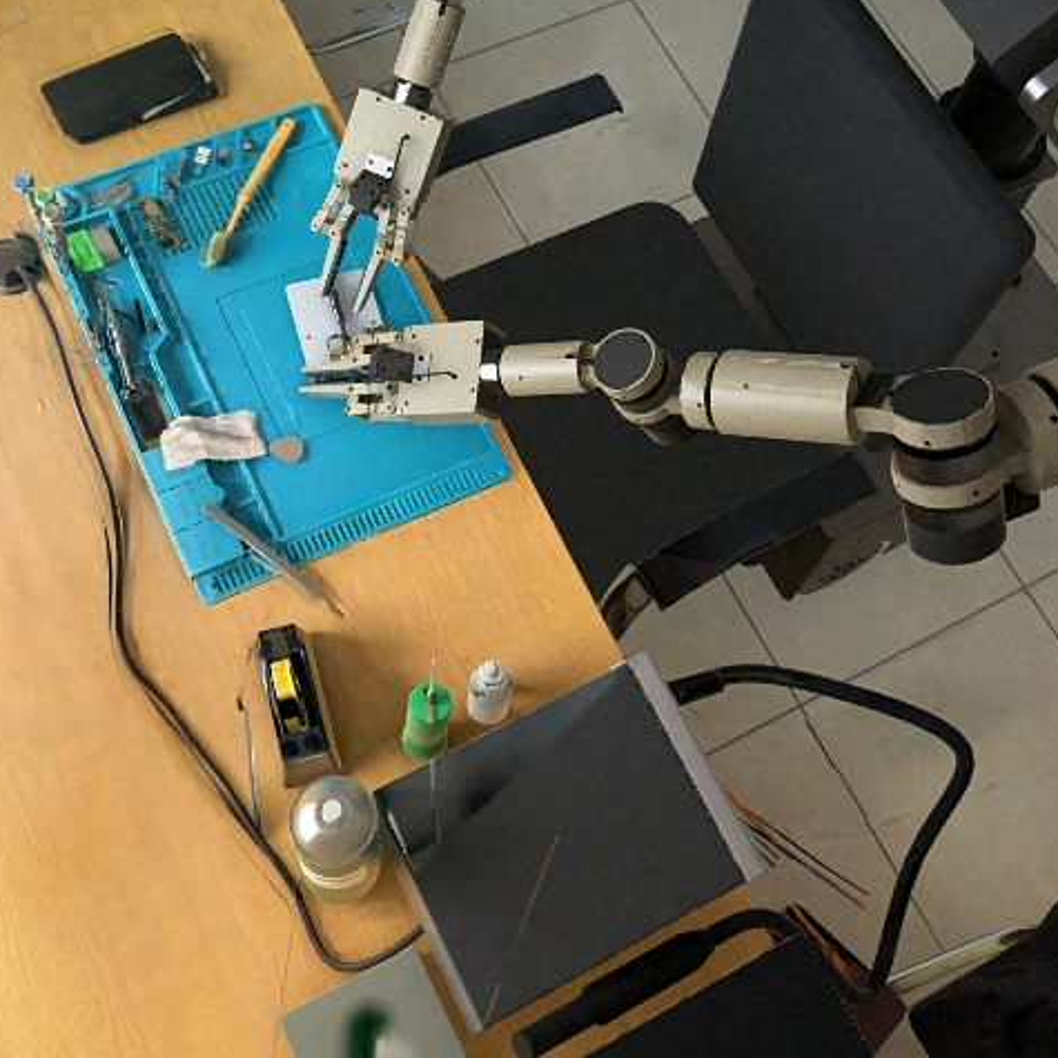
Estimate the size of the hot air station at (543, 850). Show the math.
Real size ≈ 24.9 cm
Endpoints: (415, 917), (710, 765)
Size in pixels = √((710 - 415)² + (917 - 765)²) = 332 px
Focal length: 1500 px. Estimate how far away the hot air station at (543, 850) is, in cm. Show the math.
Distance from the camera = focal length · real size / size in pixels = 1500 · 24.9 / 332 = 112.5 cm
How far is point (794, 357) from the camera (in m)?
1.179
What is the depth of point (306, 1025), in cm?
112.7
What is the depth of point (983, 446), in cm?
111.6
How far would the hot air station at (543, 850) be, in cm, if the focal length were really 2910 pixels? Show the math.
Distance from the camera = focal length · real size / size in pixels = 2910 · 24.9 / 332 = 218.2 cm
